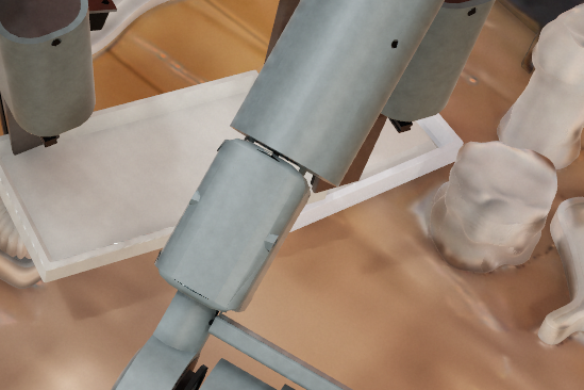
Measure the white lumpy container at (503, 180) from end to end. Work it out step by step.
Real size ~ 8.4 cm
Edges: (468, 270), (511, 148)
Apparent size = sqrt((511 - 468)**2 + (270 - 148)**2) = 129 px
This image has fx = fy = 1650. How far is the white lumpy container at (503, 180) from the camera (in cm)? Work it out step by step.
Distance from the camera = focal length * real size / apparent size = 1650 * 8.4 / 129 = 107.4 cm
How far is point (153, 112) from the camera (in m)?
1.028
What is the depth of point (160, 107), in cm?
102.9
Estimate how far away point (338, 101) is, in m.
0.676
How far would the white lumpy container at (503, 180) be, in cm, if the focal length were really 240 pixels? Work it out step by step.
Distance from the camera = focal length * real size / apparent size = 240 * 8.4 / 129 = 15.6 cm
